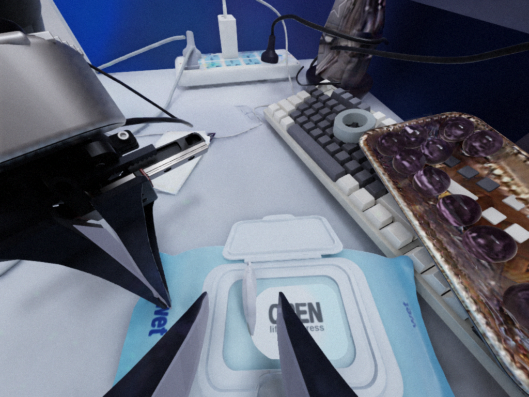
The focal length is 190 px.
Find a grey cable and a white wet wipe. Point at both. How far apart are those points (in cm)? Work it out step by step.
Grey cable: at (183, 66), depth ≈ 35.9 cm
White wet wipe: at (247, 300), depth ≈ 10.6 cm
Difference across the image ≈ 34.2 cm
Depth difference = 35.9 - 10.6 = 25.3 cm
Distance = sqrt(difference across the image^2 + depth difference^2) = sqrt(34.2^2 + 25.3^2) = 42.5 cm
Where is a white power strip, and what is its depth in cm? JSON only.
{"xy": [255, 71], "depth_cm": 41.6}
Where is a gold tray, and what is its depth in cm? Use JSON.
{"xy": [470, 274], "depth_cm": 13.1}
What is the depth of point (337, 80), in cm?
35.2
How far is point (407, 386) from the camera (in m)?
0.098
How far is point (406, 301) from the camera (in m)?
0.144
